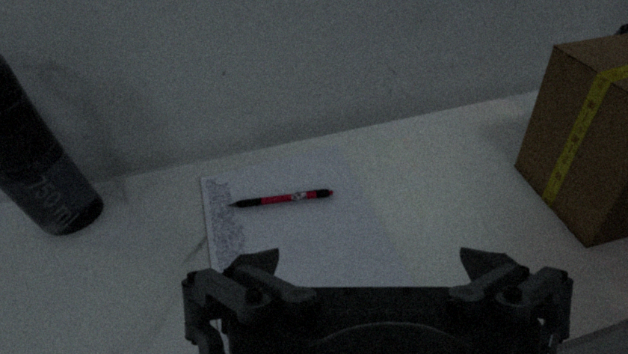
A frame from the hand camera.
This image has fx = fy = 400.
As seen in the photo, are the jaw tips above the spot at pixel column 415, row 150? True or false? False.
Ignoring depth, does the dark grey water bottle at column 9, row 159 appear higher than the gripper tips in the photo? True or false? True.
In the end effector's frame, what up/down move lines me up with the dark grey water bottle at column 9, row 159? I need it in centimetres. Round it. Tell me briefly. Shift 3 cm up.
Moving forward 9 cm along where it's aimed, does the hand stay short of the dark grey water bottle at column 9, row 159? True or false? True.
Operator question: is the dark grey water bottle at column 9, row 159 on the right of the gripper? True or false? False.
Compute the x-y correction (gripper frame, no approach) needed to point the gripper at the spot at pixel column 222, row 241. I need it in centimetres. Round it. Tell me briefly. You'd move 17 cm to the left and 7 cm down.
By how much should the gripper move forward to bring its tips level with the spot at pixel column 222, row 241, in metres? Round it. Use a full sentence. The remaining forward travel before the fingers are even with the spot at pixel column 222, row 241 is 0.25 m.
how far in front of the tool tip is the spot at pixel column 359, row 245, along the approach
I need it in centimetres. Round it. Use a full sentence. Only counting the approach direction, the spot at pixel column 359, row 245 is forward of the fingertip plane by 23 cm.
